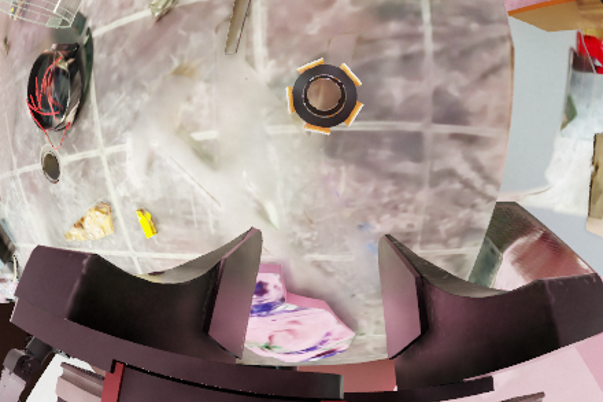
- fingertips → the crumpled golden-brown wad: 30.3 centimeters
- fingertips → the spot at x=50, y=117: 37.0 centimeters
- the spot at x=84, y=236 L/R of the gripper: left
